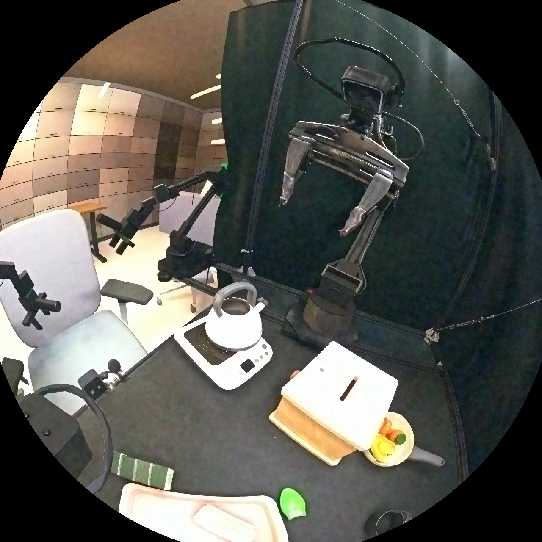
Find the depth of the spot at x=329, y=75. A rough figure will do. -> 37 centimetres.
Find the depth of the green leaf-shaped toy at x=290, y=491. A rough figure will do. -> 15 centimetres.
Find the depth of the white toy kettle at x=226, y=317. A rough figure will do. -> 36 centimetres.
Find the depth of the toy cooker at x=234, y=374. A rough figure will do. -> 32 centimetres.
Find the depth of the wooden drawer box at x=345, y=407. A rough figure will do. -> 21 centimetres.
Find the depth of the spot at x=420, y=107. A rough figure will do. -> 31 centimetres.
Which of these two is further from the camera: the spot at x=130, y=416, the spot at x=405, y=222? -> The spot at x=405, y=222.
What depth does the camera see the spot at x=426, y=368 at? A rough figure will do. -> 40 centimetres.
